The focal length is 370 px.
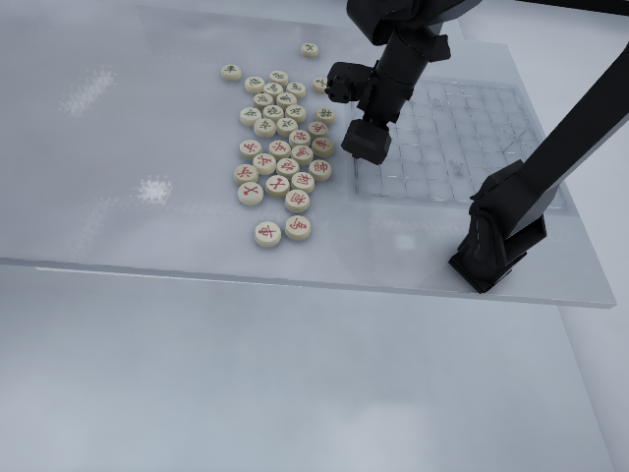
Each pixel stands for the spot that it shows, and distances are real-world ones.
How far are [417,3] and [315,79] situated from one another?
361 mm

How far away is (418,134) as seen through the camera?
670 mm

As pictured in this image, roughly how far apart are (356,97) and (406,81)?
7.2 cm

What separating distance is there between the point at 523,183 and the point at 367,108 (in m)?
0.236

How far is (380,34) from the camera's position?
46.8cm

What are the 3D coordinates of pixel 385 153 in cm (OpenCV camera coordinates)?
(9.5, -11.0, 49.0)

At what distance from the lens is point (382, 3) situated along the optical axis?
1.347ft

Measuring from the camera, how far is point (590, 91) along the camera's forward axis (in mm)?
292

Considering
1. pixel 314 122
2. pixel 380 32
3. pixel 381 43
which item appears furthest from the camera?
pixel 314 122

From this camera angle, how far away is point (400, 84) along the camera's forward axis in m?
0.471

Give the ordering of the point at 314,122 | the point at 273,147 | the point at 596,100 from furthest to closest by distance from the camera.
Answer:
the point at 314,122 → the point at 273,147 → the point at 596,100

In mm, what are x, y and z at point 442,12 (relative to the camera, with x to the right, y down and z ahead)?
(129, -226, 369)

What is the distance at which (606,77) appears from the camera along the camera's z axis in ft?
0.914

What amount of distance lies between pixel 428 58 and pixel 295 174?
0.814ft

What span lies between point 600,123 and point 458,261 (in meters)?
0.250

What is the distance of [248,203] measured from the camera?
547mm

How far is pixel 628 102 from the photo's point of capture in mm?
273

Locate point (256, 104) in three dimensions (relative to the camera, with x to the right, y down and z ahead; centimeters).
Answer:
(-10.3, -23.4, 66.7)

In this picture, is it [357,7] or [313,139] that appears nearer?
[357,7]

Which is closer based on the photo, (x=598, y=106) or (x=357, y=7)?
(x=598, y=106)

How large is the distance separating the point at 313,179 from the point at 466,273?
262mm

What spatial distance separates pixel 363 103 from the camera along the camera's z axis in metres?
0.509

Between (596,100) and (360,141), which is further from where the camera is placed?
(360,141)
